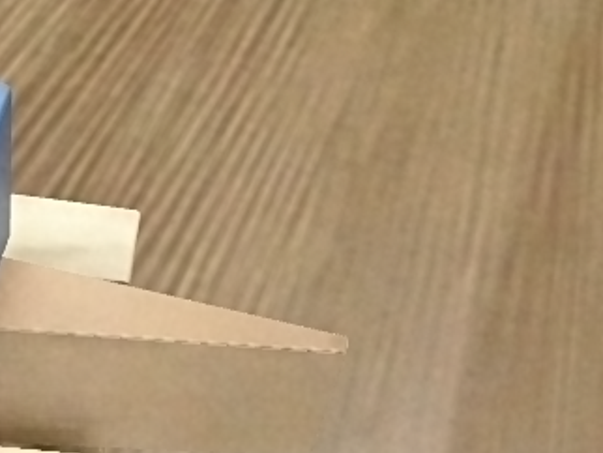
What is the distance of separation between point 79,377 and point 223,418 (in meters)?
0.023

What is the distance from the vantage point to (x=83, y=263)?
187mm

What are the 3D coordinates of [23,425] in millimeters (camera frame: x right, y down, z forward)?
(-41, 29, 175)

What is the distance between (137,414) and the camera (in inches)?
6.87

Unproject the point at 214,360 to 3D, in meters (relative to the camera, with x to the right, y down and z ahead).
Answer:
(-0.012, 0.019, 0.165)

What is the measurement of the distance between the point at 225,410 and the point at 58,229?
0.139 feet

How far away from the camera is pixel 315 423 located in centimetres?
17.9

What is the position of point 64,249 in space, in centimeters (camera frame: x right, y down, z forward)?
(-3.8, 0.4, 18.8)

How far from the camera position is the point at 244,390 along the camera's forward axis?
6.72 inches

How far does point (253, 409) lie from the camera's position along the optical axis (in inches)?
6.88

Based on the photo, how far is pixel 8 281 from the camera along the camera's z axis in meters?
0.162

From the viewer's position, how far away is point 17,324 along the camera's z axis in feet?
0.519

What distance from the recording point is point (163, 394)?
0.171 m

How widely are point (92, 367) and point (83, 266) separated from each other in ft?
0.086

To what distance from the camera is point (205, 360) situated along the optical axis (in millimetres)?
165

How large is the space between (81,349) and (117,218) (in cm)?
3.8
